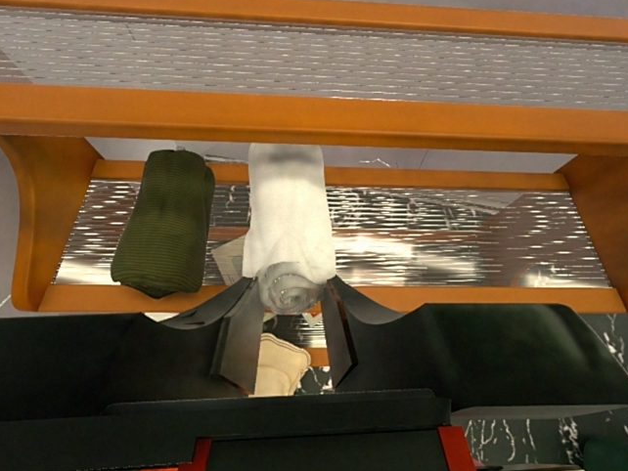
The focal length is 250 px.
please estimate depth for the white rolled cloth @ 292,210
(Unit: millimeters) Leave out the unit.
121
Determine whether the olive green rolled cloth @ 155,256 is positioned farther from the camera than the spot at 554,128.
Yes.
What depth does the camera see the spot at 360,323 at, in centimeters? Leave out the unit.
6.8
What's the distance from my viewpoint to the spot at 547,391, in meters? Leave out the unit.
0.029
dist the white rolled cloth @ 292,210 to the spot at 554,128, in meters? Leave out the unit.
0.120
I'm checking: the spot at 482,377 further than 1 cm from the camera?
Yes.
